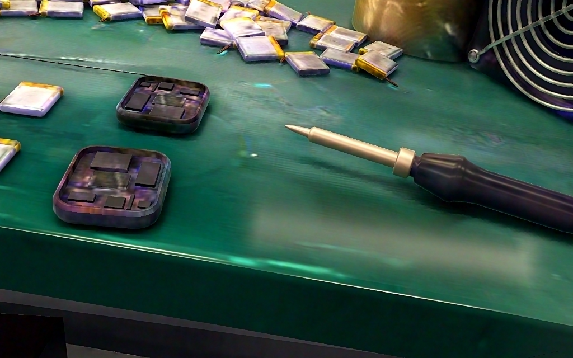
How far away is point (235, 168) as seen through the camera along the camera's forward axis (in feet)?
0.827

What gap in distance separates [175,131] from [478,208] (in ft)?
0.439

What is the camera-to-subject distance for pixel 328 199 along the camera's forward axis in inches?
9.51

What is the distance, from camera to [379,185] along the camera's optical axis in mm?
255

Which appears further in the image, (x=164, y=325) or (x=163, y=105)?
(x=164, y=325)

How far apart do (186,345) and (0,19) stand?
2.766ft

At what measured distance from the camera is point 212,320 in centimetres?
21.8

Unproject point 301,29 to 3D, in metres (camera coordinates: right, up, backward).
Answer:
(0.010, 0.100, -0.399)

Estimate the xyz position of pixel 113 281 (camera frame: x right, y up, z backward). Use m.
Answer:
(-0.061, -0.036, -0.212)

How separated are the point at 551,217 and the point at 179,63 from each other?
20.6 centimetres

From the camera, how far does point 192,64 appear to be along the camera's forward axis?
33.4 cm

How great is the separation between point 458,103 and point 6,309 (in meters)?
1.031

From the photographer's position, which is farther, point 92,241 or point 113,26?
point 113,26

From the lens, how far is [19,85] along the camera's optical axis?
10.97 inches

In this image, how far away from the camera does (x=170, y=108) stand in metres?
0.272

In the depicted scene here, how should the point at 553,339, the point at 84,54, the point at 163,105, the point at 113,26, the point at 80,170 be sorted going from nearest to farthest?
the point at 553,339
the point at 80,170
the point at 163,105
the point at 84,54
the point at 113,26

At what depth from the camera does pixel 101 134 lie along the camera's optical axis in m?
0.261
